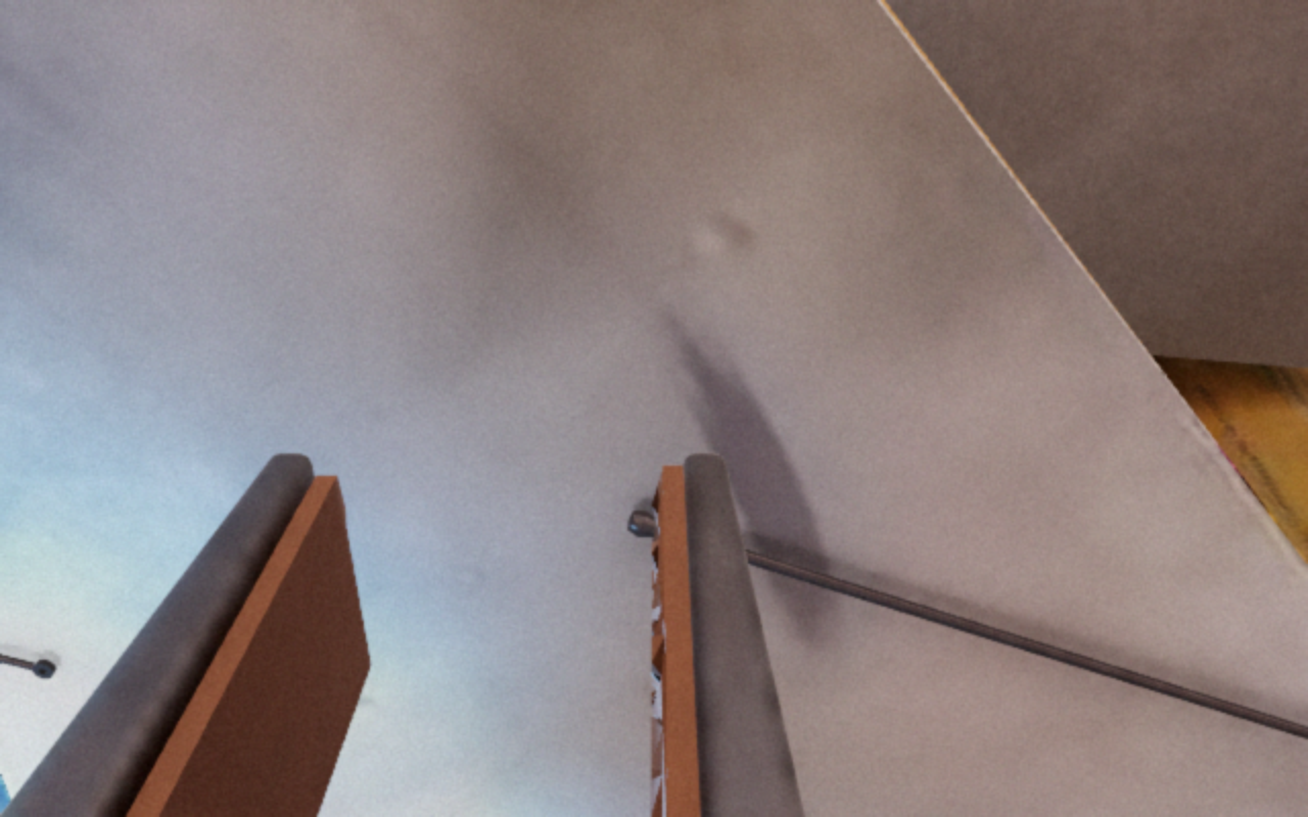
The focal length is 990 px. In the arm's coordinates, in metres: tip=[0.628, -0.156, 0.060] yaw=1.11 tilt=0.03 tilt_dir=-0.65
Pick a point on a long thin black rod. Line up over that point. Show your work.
Long thin black rod: at (1272, 722)
Going straight down, the gripper lands at: (541, 400)
Gap right in the image ≈ 0.113 m
Gap up in the image ≈ -0.057 m
Image right, in the arm's axes = (cos(yaw), sin(yaw)) = (cos(1.11), sin(1.11)) = (0.445, 0.896)
Image up, in the arm's axes = (-sin(yaw), cos(yaw)) = (-0.896, 0.445)
Move = gap right × image right + gap up × image up = 0.113 × (0.445, 0.896) + (-0.057) × (-0.896, 0.445) = (0.101, 0.076) m
Goal = tip + move = (0.628, -0.156) + (0.101, 0.076) = (0.729, -0.080) m
Length of the move = √(0.101² + 0.076²) = 0.126 m
Lined up before moving (within 0.02 m)? 0.126 ≥ 0.02, so no
